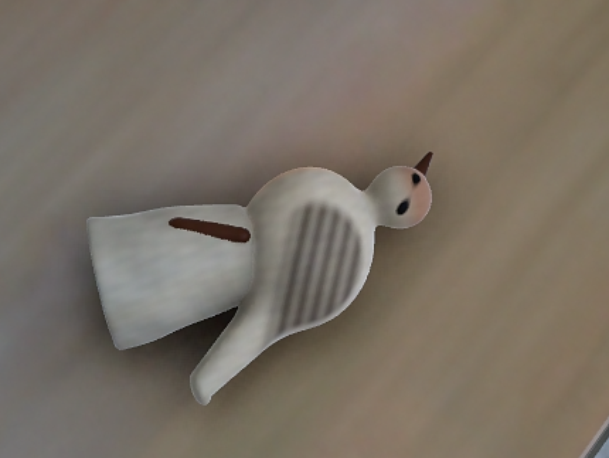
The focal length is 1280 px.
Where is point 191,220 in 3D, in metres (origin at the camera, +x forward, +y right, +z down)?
(0.254, -0.022, -0.002)

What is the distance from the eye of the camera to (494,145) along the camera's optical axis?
0.29m

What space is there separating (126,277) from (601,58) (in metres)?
0.13

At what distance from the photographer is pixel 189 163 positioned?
0.29 meters

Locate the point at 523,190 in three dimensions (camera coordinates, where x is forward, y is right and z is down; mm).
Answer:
(288, 49, -9)

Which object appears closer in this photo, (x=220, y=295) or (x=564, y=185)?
(x=220, y=295)

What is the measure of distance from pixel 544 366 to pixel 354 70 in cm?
8.1

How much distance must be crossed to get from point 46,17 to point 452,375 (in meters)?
0.13

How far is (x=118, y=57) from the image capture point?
298mm

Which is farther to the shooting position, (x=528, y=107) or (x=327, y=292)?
(x=528, y=107)

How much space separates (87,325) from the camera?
272 mm

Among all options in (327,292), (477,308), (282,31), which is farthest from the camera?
(282,31)

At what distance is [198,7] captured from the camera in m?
0.30

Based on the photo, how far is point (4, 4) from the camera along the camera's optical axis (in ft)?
0.99

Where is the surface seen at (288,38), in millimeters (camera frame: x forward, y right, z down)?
(301, -4, -45)

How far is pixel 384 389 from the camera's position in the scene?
0.884 feet

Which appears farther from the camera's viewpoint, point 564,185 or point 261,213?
point 564,185

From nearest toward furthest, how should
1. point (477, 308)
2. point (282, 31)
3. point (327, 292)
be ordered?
point (327, 292)
point (477, 308)
point (282, 31)

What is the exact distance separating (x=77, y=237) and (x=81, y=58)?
0.04 meters

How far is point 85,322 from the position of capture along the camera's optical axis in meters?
0.27

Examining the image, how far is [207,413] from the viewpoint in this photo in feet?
0.87
